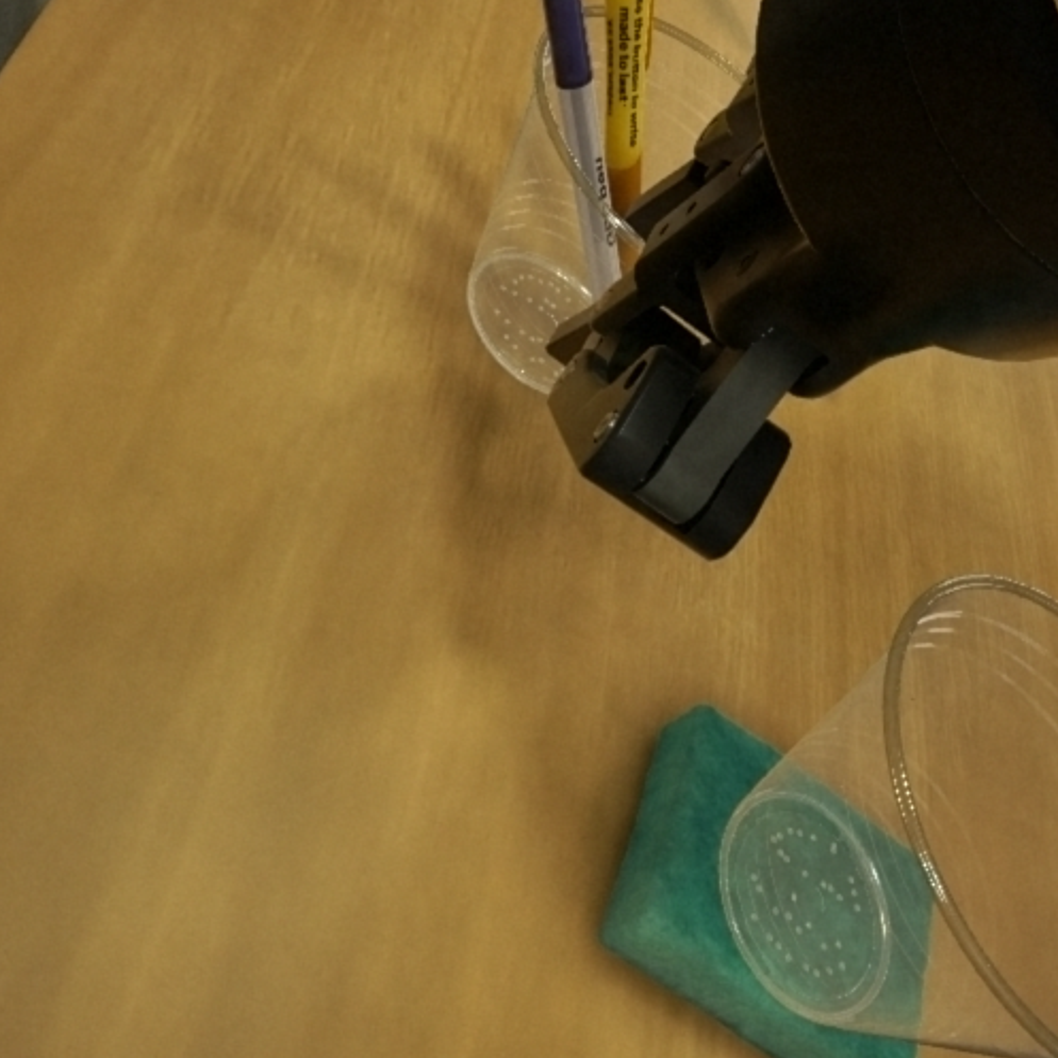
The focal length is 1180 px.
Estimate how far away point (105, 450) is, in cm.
25.2
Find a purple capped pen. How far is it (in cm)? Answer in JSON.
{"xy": [575, 62], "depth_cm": 27.6}
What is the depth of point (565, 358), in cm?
27.7
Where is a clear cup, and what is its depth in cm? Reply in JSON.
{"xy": [871, 831], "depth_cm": 20.6}
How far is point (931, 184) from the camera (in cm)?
13.0
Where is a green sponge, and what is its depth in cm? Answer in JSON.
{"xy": [688, 773], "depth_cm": 27.1}
